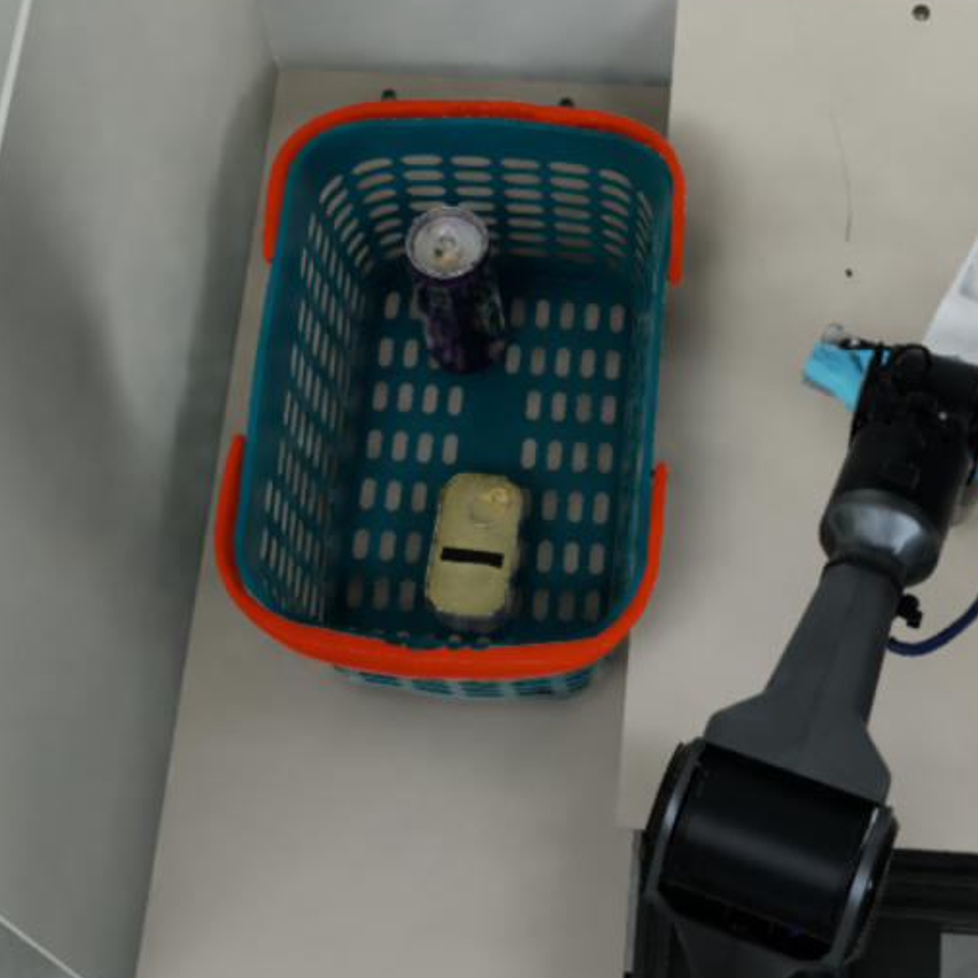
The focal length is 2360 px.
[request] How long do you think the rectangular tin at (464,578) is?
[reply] Roughly 0.11 m.
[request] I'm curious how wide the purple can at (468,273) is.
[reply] About 0.06 m.
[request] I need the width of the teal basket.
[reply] Looks like 0.26 m.
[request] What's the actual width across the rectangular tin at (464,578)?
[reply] It measures about 0.06 m.
